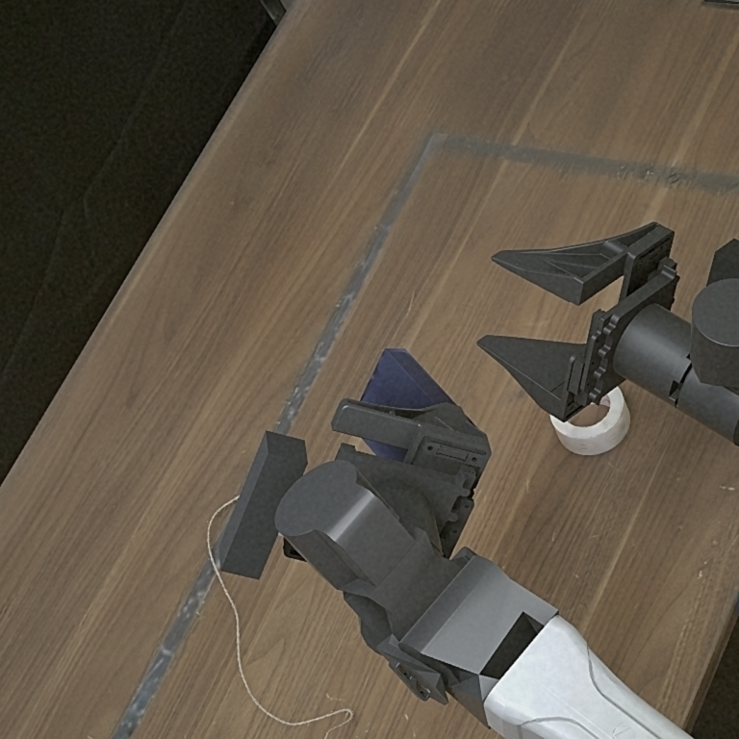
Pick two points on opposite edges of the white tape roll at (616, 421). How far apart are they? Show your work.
Actual size ≈ 6.5 cm
Opposite edges: (560, 440), (629, 412)
Apparent size = sqrt((629 - 560)^2 + (440 - 412)^2) = 74 px
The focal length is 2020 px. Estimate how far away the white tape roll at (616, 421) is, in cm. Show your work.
Depth = focal length * actual size / apparent size = 2020 * 6.5 / 74 = 177.4 cm
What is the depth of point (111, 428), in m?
1.981
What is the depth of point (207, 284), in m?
2.052
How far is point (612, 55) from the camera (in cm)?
205.6
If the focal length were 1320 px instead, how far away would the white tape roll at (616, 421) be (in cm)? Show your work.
Depth = focal length * actual size / apparent size = 1320 * 6.5 / 74 = 115.9 cm
